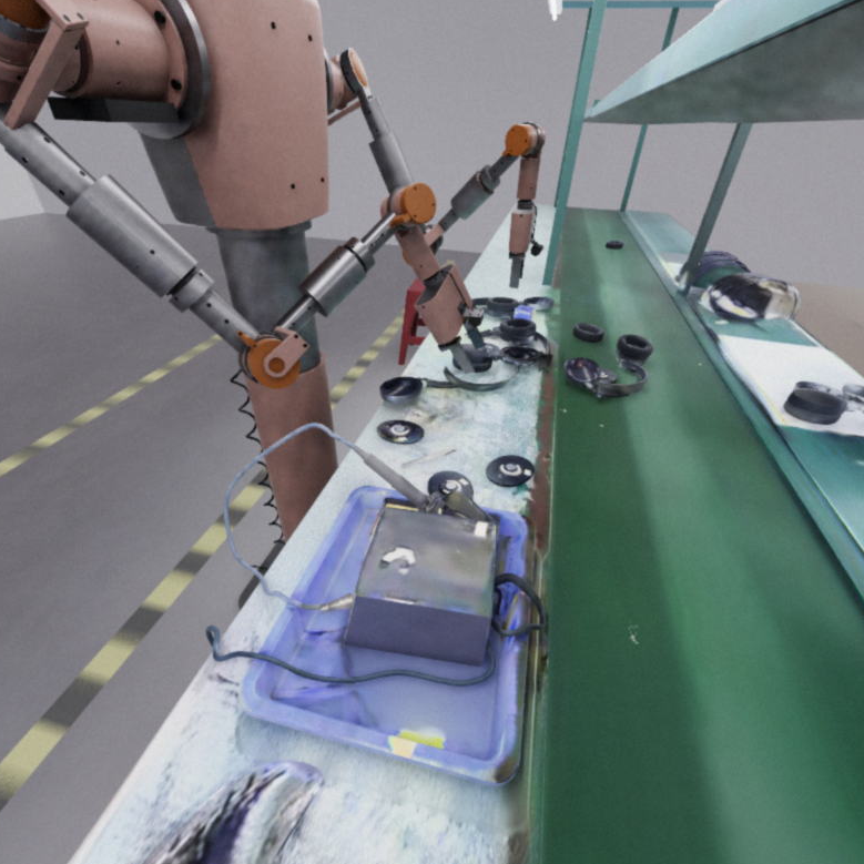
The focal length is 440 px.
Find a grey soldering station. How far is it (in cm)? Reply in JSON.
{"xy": [408, 612], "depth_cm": 46.6}
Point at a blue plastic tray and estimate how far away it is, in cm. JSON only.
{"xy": [370, 709], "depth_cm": 47.2}
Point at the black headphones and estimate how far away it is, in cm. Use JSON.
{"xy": [414, 385], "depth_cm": 103.1}
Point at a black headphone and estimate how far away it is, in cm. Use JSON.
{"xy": [517, 326], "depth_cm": 129.9}
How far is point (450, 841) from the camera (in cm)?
39.0
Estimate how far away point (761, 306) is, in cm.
149.3
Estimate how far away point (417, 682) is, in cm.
49.6
